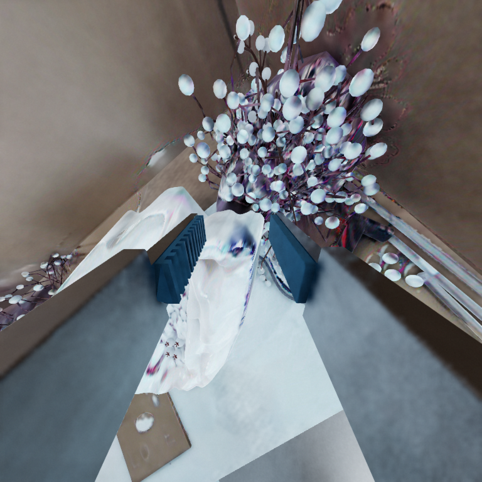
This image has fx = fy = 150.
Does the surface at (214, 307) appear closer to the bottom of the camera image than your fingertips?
Yes.
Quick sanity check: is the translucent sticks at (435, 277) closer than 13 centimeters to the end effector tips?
no
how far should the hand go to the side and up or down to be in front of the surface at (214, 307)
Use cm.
2.8 centimeters to the left and 11.4 centimeters down to line up with the surface at (214, 307).
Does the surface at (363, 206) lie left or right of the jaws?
Confirmed: right.
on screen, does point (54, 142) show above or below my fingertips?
Point (54, 142) appears above the fingertips in the shot.
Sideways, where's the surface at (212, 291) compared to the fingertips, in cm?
Probably 3.1 centimeters to the left.
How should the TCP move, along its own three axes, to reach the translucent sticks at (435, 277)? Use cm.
Using the gripper's own axes, the move from the fingertips to the translucent sticks at (435, 277) is 28.2 centimeters to the right, 10.8 centimeters down and 7.6 centimeters forward.
